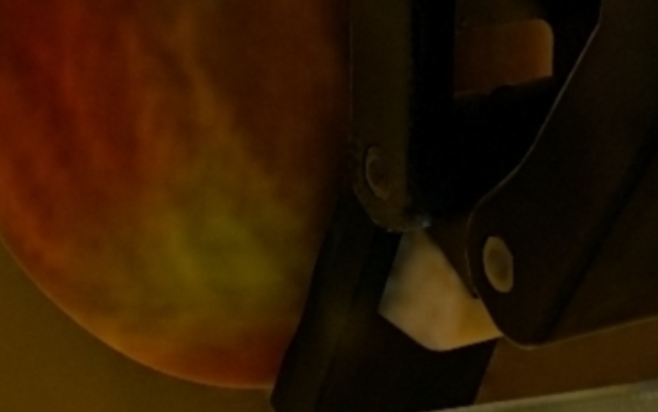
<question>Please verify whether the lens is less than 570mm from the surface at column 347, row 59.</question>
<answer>Yes</answer>
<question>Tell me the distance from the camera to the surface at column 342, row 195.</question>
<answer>320mm</answer>
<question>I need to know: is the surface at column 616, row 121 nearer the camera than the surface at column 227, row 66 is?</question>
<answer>Yes</answer>
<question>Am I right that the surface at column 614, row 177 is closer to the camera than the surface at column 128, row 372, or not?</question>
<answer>Yes</answer>
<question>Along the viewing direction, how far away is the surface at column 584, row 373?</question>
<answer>393mm</answer>
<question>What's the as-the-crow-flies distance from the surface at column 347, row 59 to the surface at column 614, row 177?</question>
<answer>54mm</answer>
